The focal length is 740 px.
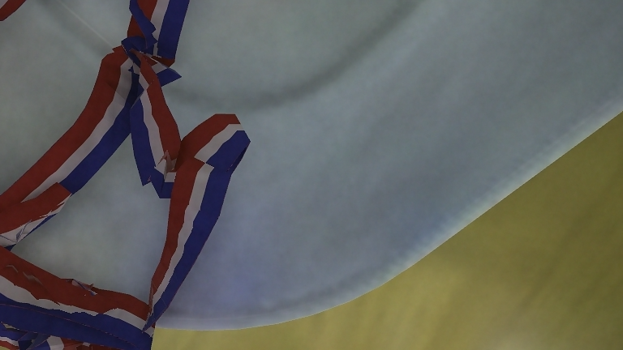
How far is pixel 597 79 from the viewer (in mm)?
107

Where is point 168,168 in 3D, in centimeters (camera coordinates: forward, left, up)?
(12.3, 2.4, 0.1)

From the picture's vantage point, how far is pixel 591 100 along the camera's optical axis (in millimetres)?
106

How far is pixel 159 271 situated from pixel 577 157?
0.375ft

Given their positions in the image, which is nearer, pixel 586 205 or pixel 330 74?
pixel 330 74

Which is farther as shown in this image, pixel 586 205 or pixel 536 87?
pixel 586 205

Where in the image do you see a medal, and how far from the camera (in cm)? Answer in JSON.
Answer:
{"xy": [128, 95], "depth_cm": 12.9}

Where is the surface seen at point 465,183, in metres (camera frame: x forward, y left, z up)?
(0.116, -0.024, -0.001)

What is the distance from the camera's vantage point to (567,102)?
0.359 feet

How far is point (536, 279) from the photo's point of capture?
20.5 cm

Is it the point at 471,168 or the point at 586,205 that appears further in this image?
the point at 586,205

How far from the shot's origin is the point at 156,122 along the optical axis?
12.3 centimetres

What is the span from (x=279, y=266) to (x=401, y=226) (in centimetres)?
2.4

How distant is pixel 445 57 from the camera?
14.2 cm

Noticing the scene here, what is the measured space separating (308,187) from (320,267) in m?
0.023

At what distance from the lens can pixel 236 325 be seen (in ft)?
0.415

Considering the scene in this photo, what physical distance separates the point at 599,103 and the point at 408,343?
0.420 feet

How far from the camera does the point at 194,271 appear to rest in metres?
0.133
